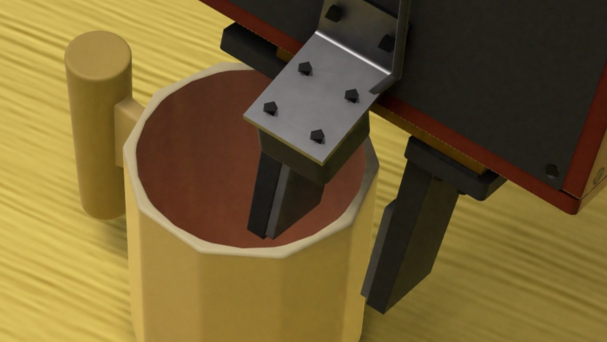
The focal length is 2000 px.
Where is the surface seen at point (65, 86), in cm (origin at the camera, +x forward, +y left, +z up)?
(78.0, 9.3, 3.3)

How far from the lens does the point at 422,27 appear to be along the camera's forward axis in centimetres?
54.2

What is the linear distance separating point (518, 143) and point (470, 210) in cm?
21.0

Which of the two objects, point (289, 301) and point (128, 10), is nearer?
point (289, 301)

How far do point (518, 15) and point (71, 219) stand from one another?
0.266 m

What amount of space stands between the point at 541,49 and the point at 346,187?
15.5cm

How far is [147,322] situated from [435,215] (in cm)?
11.8

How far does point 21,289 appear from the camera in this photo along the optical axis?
719 millimetres

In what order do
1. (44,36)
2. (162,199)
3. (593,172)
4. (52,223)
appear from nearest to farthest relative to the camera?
(593,172)
(162,199)
(52,223)
(44,36)

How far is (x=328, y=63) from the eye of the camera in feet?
1.824

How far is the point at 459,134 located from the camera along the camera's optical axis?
1.809 feet

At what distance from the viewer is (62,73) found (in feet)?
2.572

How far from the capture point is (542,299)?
2.378 ft

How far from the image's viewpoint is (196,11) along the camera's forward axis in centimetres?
80.7

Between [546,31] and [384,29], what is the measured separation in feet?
0.164

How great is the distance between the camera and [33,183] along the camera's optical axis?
749 millimetres

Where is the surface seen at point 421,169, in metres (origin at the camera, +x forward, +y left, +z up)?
(0.575, -0.034, 0.000)

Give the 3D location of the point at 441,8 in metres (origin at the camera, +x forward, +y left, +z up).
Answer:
(0.536, -0.037, 0.043)

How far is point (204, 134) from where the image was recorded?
26.48 inches

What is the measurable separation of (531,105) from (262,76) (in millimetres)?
145

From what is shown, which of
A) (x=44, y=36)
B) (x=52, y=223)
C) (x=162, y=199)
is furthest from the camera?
(x=44, y=36)

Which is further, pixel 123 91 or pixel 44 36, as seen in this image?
pixel 44 36

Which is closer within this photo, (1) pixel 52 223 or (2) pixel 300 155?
(2) pixel 300 155
